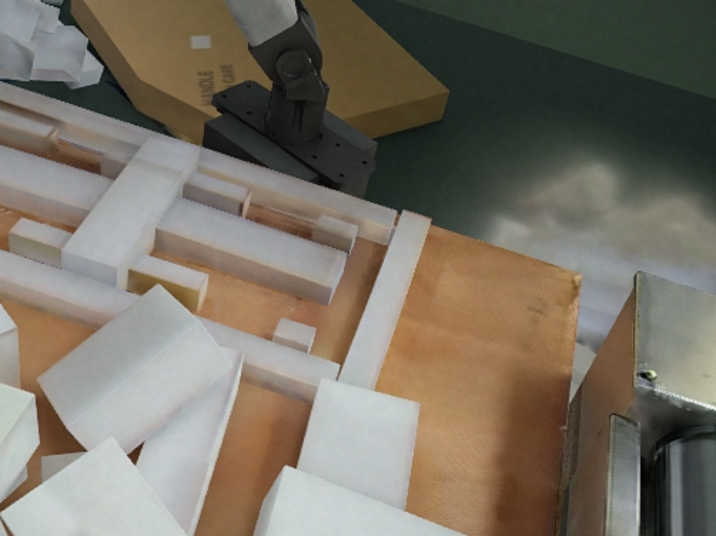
which is nearer, the spot at (313, 33) or the white tilted foam block at (147, 357)
Format: JSON
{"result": "white tilted foam block at (147, 357)"}
Let me know the depth of the spot at (515, 183). Report lengths in inches. Format: JSON
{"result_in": 88.8}
Can you estimate how far the spot at (96, 362) is from the white tilted foam block at (147, 357)? Report lengths in inches. Format: JSON
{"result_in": 1.9}
Looking at this photo, what's the depth of the spot at (341, 398)? Report lengths in inches. Format: JSON
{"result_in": 29.1}
What is the depth value of the spot at (703, 444)? Report lengths in inches. Format: JSON
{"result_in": 26.7}
